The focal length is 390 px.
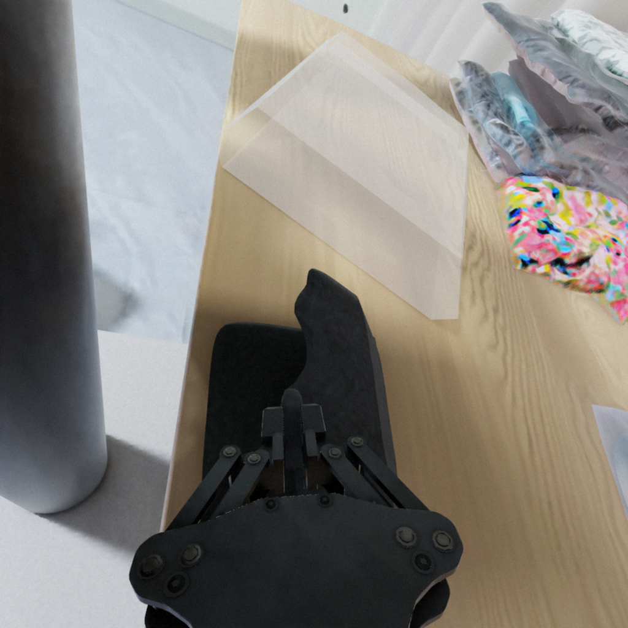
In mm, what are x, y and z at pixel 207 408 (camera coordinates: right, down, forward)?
(-66, 58, 242)

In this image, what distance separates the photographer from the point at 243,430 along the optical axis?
242mm

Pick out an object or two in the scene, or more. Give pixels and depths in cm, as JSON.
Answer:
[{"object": "clear plastic bag", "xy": [360, 200], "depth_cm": 41.7}, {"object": "bagged grey garment", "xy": [555, 57], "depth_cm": 47.8}]

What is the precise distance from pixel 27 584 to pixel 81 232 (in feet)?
1.930

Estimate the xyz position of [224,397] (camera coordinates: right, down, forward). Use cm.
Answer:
(-5.7, 5.3, 24.8)

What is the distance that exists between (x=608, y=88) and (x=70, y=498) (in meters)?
0.839

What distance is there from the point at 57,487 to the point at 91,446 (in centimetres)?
7.0

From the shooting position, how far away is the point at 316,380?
204 millimetres

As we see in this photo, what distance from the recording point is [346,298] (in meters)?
0.258

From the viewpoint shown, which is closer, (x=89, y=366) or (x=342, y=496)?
(x=342, y=496)

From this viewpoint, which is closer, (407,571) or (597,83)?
(407,571)

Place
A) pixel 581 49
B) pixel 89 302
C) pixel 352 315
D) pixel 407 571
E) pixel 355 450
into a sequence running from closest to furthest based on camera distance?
pixel 407 571
pixel 355 450
pixel 89 302
pixel 352 315
pixel 581 49

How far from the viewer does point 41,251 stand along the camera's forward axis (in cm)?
14.3

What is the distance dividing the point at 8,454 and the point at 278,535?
256mm

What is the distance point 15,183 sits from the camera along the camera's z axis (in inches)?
4.49

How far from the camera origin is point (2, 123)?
9.9 centimetres

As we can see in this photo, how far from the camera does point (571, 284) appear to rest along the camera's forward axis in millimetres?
500

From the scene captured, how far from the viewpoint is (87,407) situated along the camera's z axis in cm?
31.3
